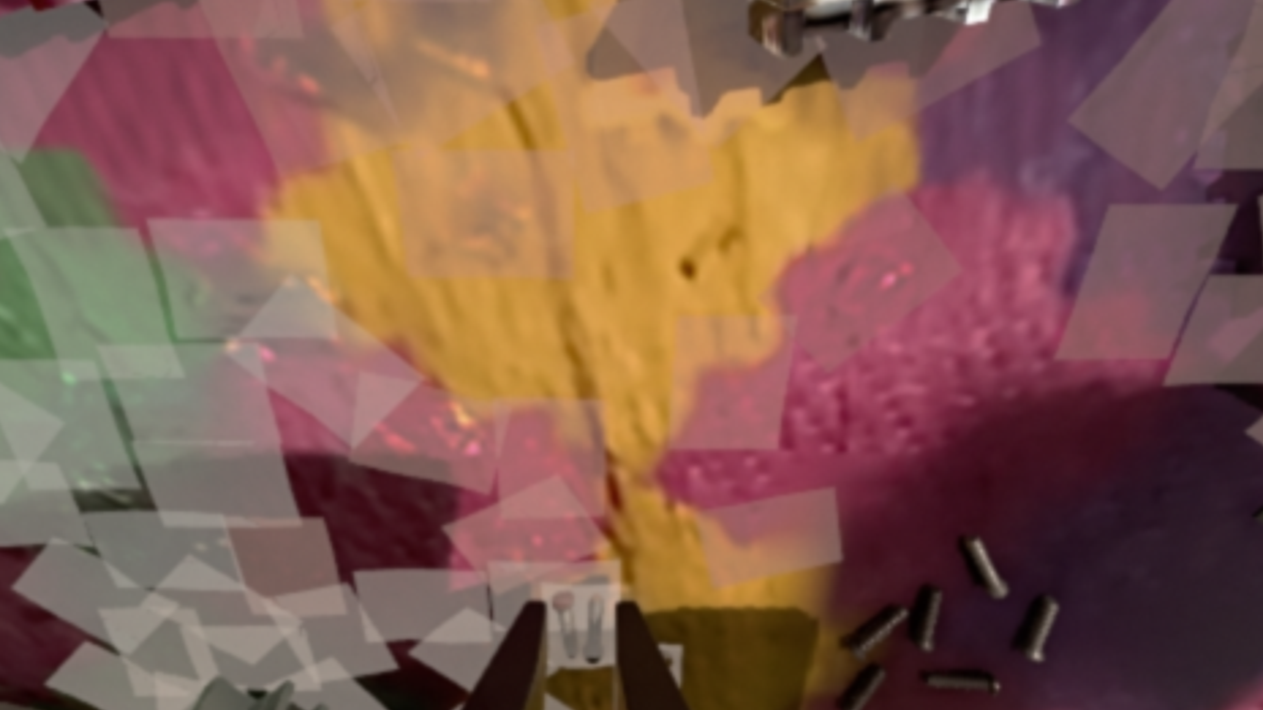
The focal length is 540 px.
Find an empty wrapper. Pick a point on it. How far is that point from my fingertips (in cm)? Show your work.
Where the fingertips would meet: pixel (576, 619), depth ≈ 10.8 cm
Empty wrapper: pixel (292, 327), depth ≈ 9.3 cm
Forward = object depth - fingertip depth = 9.3 - 10.8 = -1.5 cm
Right of the fingertips ≈ -4.8 cm
Down from the fingertips ≈ -5.9 cm
Total distance = sqrt(forward^2 + right^2 + down^2) = sqrt((-1.5)^2 + (-4.8)^2 + (-5.9)^2) = 7.8 cm
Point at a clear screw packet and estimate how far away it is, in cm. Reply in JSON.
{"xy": [578, 629], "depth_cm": 10.3}
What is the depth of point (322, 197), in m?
0.087
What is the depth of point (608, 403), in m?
0.101
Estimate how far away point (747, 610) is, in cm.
12.1
